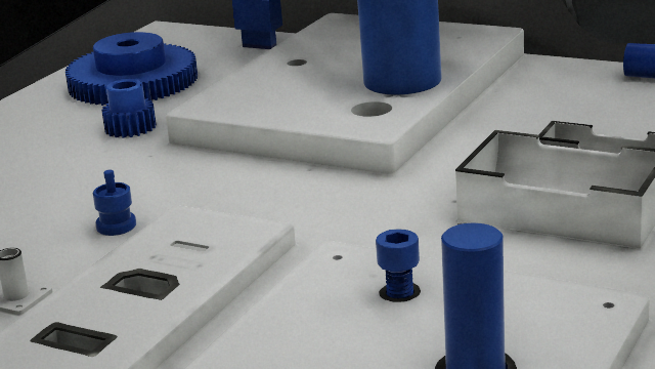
Query: How far is the big blue gear at [90, 80] from the small blue gear at [130, 110]? Give it in centimetres.
Result: Roughly 5.4 centimeters in a straight line.
Query: Guess how far the big blue gear at [90, 80] is from the lens. Give it in centimetres.
Result: It's roughly 60.0 centimeters from the lens.
Query: From the camera's point of view, is the small blue gear at [130, 110] more than 31 centimeters away?
Result: Yes.
Query: Is the point at [415, 195] nearer than 110 centimeters to the camera or not?
Result: Yes.
Query: Depth estimate for the point at [501, 80], please. Give it in centimetres.
Result: Its depth is about 58.7 centimeters.
